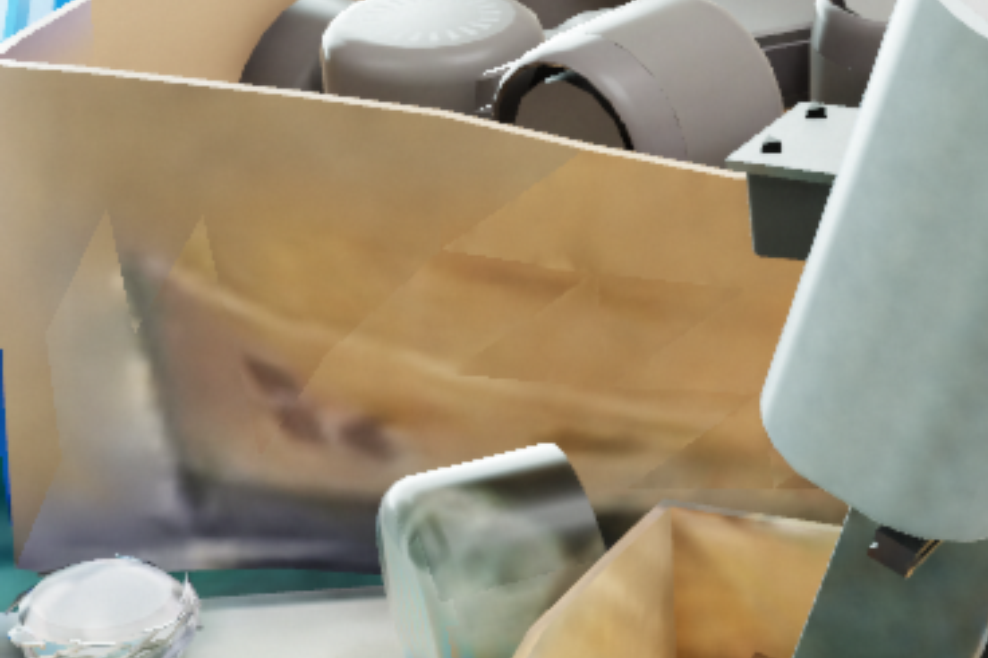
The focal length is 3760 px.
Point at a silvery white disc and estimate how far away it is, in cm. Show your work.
Position in the image: (132, 635)
Endpoints: (8, 639), (198, 601)
Apparent size = sqrt((198 - 8)**2 + (639 - 601)**2) = 194 px
Real size ~ 4.5 cm
Depth = focal length * real size / apparent size = 3760 * 4.5 / 194 = 87.2 cm
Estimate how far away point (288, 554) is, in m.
0.957
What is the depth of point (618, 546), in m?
0.821
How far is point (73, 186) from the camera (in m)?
0.882
